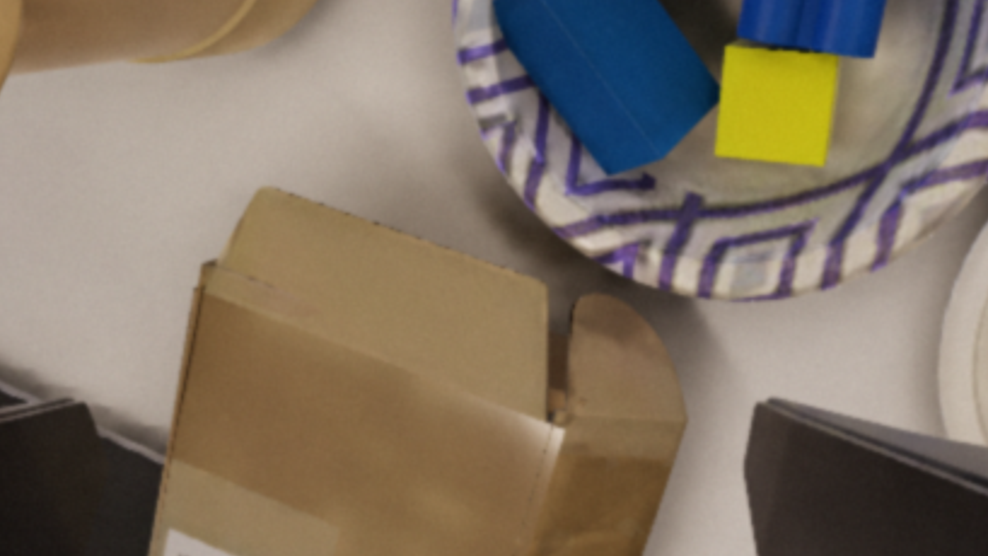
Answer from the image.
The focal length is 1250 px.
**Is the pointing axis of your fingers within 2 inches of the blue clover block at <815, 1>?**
No

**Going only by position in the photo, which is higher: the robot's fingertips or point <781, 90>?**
In the photo, point <781, 90> appears higher than the robot's fingertips.

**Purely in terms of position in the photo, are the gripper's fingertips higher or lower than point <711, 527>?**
In the photo, the gripper's fingertips appear higher than point <711, 527>.

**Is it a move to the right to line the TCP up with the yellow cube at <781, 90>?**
Yes

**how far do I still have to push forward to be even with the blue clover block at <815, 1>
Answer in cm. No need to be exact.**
The blue clover block at <815, 1> is 19 centimetres ahead.

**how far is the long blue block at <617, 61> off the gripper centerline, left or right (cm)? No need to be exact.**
4 centimetres right, more or less.

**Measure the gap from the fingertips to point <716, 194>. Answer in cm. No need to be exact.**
Looks like 24 centimetres.

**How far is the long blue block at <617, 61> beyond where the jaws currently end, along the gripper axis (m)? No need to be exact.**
Approximately 0.19 metres.

